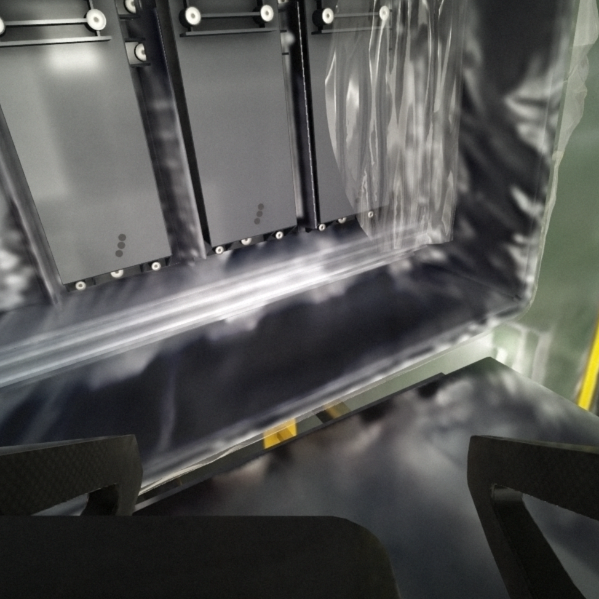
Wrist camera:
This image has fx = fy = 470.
[request] Can you tell if the clear plastic liner film @ (404,119) is more than 30 inches away from the camera? Return a boolean.
[reply] False
[request] how far away is the point at (197,41) from the camera in this shot
[reply] 12.4 inches.
[request] I want to know how far the point at (77,540) is from the clear plastic liner film @ (404,119).
[reply] 15.8 inches.
